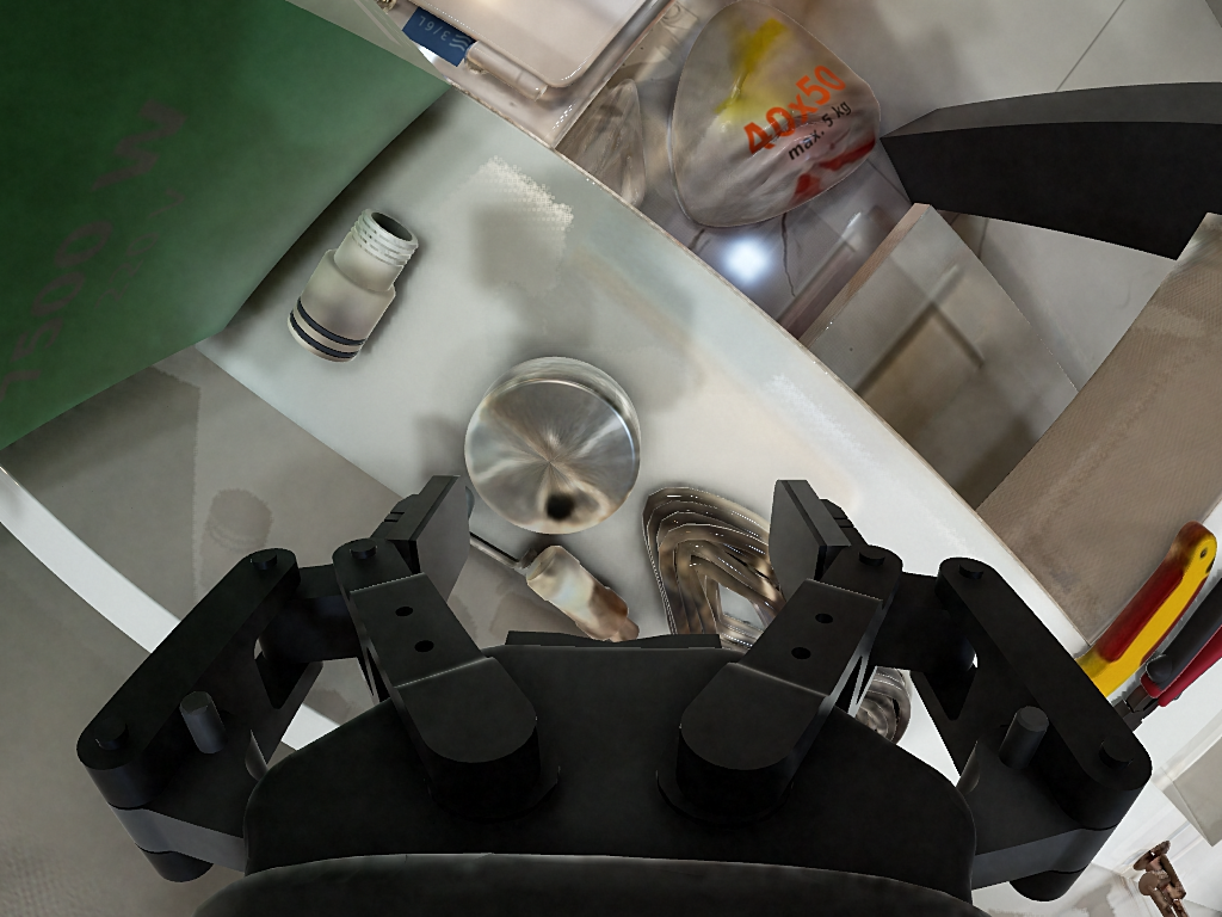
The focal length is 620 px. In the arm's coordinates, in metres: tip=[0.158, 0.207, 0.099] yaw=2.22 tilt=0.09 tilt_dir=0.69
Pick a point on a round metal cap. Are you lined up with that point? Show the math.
Round metal cap: pixel (561, 454)
Where the gripper would land: (620, 444)
Gap right in the image ≈ -0.018 m
Gap up in the image ≈ -0.002 m
Image right, in the arm's axes = (cos(yaw), sin(yaw)) = (cos(2.22), sin(2.22)) = (-0.605, 0.797)
Image up, in the arm's axes = (-sin(yaw), cos(yaw)) = (-0.797, -0.605)
Move = gap right * image right + gap up * image up = -0.018 * (-0.605, 0.797) + (-0.002) * (-0.797, -0.605) = (0.012, -0.013) m
Target = tip + move = (0.158, 0.207) + (0.012, -0.013) = (0.170, 0.194) m
Length of the move = sqrt(0.012^2 + (-0.013)^2) = 0.018 m
Lined up (within 0.02 m)? 0.018 < 0.02, so yes
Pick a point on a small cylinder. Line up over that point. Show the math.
Small cylinder: pixel (599, 601)
Where the gripper would land: (620, 444)
Gap right in the image ≈ -0.007 m
Gap up in the image ≈ -0.062 m
Image right, in the arm's axes = (cos(yaw), sin(yaw)) = (cos(2.22), sin(2.22)) = (-0.605, 0.797)
Image up, in the arm's axes = (-sin(yaw), cos(yaw)) = (-0.797, -0.605)
Move = gap right * image right + gap up * image up = -0.007 * (-0.605, 0.797) + (-0.062) * (-0.797, -0.605) = (0.054, 0.032) m
Target = tip + move = (0.158, 0.207) + (0.054, 0.032) = (0.212, 0.239) m
Length of the move = sqrt(0.054^2 + 0.032^2) = 0.063 m
Lined up already (within 0.02 m)? 0.063 >= 0.02, so no
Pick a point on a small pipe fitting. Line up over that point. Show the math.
Small pipe fitting: pixel (355, 279)
Where the gripper would land: (620, 444)
Gap right in the image ≈ -0.077 m
Gap up in the image ≈ 0.054 m
Image right, in the arm's axes = (cos(yaw), sin(yaw)) = (cos(2.22), sin(2.22)) = (-0.605, 0.797)
Image up, in the arm's axes = (-sin(yaw), cos(yaw)) = (-0.797, -0.605)
Move = gap right * image right + gap up * image up = -0.077 * (-0.605, 0.797) + 0.054 * (-0.797, -0.605) = (0.004, -0.094) m
Target = tip + move = (0.158, 0.207) + (0.004, -0.094) = (0.162, 0.113) m
Length of the move = sqrt(0.004^2 + (-0.094)^2) = 0.094 m
Lined up already (within 0.02 m)? 0.094 >= 0.02, so no
